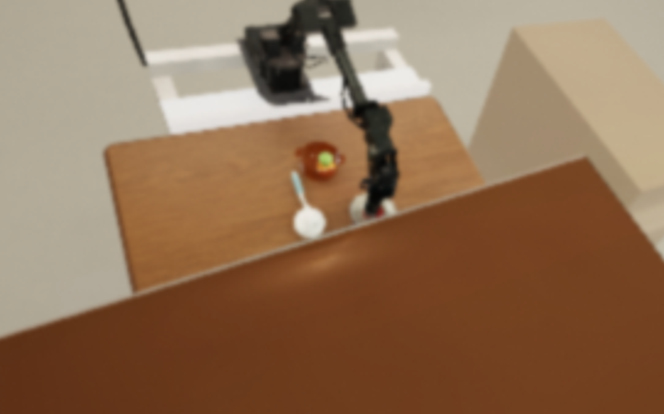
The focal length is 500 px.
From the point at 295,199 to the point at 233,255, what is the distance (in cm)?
17.6

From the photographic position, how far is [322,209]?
1075 mm

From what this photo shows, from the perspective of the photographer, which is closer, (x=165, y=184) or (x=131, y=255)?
(x=131, y=255)

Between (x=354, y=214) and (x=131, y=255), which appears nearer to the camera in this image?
(x=131, y=255)

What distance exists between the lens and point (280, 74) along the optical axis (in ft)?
3.976

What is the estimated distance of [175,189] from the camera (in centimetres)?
108.7

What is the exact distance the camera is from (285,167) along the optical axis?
1.139 meters

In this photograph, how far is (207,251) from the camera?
1002 mm

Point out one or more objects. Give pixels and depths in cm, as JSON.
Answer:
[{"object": "orange transparent bowl", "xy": [309, 158], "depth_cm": 115.7}]

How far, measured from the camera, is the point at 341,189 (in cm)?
111.0

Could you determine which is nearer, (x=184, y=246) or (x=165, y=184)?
(x=184, y=246)

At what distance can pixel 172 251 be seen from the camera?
999mm

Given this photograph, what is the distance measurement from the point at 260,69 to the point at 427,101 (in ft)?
1.328

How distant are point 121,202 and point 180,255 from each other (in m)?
0.166

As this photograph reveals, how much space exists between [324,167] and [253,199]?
0.159 meters

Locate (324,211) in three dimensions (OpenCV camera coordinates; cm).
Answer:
(-1.4, 1.1, 107.2)

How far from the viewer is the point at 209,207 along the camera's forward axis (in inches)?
41.93

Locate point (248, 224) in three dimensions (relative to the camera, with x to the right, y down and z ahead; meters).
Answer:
(-0.159, 0.036, 1.044)
